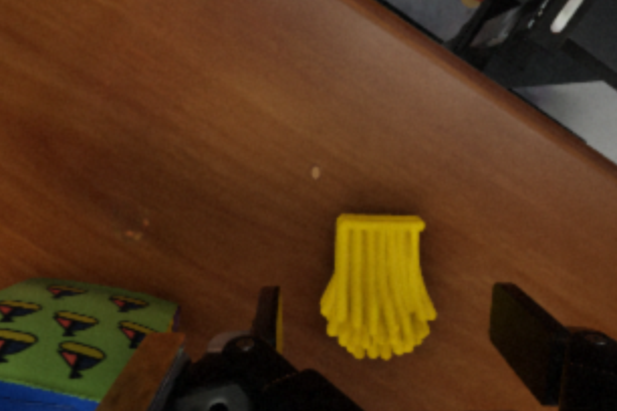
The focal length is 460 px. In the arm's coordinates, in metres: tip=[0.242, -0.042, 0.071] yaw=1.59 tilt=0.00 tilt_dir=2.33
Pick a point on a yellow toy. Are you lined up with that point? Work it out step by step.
Yellow toy: pixel (384, 315)
Going straight down, the gripper lands at: (366, 263)
Error right in the image ≈ 0.007 m
Error up in the image ≈ -0.022 m
Image right, in the arm's axes = (cos(yaw), sin(yaw)) = (cos(1.59), sin(1.59)) = (-0.019, 1.000)
Image up, in the arm's axes = (-sin(yaw), cos(yaw)) = (-1.000, -0.019)
Move = error right * image right + error up * image up = 0.007 * (-0.019, 1.000) + (-0.022) * (-1.000, -0.019) = (0.022, 0.007) m
New position = tip + move = (0.242, -0.042) + (0.022, 0.007) = (0.264, -0.035) m
Length of the move = sqrt(0.022^2 + 0.007^2) = 0.023 m
Lined up (within 0.02 m)? 0.023 >= 0.02, so no
